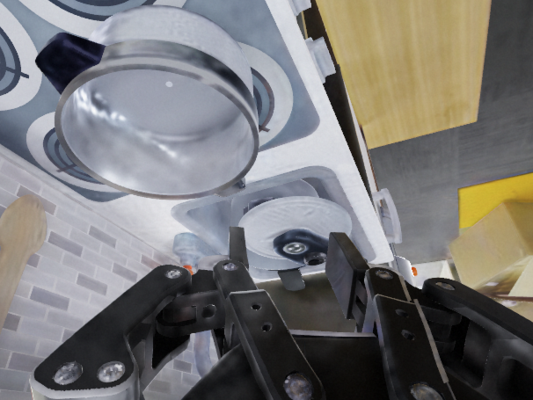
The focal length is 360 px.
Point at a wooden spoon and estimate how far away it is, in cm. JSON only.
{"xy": [24, 236], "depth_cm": 32.5}
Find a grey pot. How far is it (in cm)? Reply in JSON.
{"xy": [150, 116], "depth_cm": 28.4}
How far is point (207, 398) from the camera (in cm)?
7.4
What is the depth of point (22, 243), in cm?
32.2
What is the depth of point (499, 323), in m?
0.10
